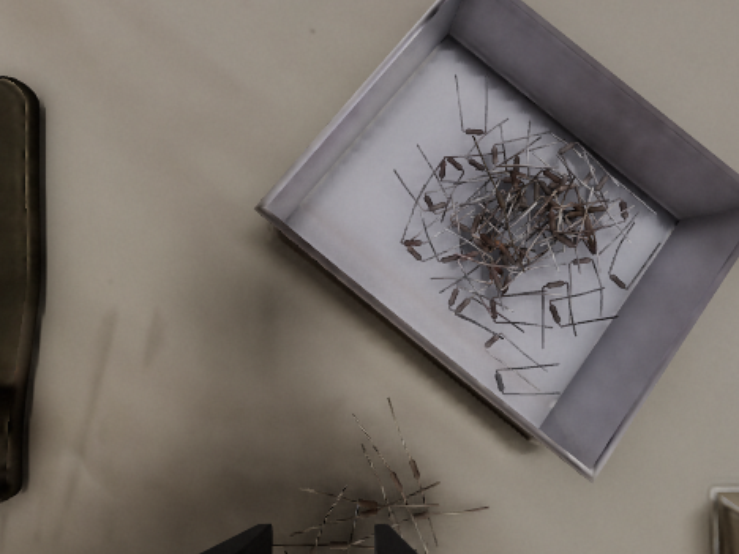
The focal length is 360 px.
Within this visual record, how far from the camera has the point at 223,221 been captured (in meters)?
0.144

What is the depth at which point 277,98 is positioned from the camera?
146 millimetres

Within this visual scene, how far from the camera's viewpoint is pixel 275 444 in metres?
0.142

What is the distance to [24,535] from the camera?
0.453 ft

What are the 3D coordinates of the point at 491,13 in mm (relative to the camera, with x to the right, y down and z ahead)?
(43, -94, 125)

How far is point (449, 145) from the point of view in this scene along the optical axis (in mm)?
145

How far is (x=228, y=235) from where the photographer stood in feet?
0.472

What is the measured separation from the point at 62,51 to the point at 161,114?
0.049 metres

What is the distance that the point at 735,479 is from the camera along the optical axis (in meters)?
0.148

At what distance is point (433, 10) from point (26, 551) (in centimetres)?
23.9

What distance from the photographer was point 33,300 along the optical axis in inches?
5.33

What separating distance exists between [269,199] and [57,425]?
0.121 m

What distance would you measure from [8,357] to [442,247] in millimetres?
164

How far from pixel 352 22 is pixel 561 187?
4.28 inches

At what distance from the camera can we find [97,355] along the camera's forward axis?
0.141m

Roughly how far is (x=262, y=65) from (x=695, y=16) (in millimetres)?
188

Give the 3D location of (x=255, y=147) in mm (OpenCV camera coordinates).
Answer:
(-47, -53, 145)

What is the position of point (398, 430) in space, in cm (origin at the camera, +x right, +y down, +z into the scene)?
(1.1, 5.8, 14.2)
